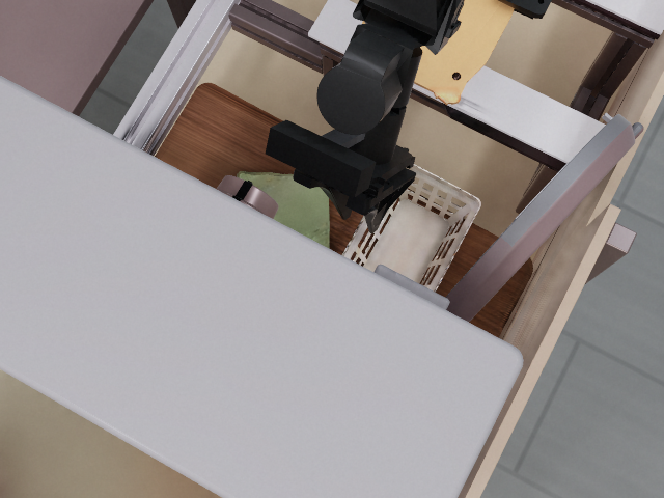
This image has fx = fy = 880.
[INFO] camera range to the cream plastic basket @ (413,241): 973 millimetres
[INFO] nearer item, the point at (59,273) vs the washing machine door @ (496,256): the point at (59,273)
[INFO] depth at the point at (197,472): 458 millimetres
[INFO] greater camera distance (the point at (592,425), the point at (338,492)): the point at (592,425)
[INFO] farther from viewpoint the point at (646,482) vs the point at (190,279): the point at (646,482)
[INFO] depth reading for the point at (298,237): 486 millimetres
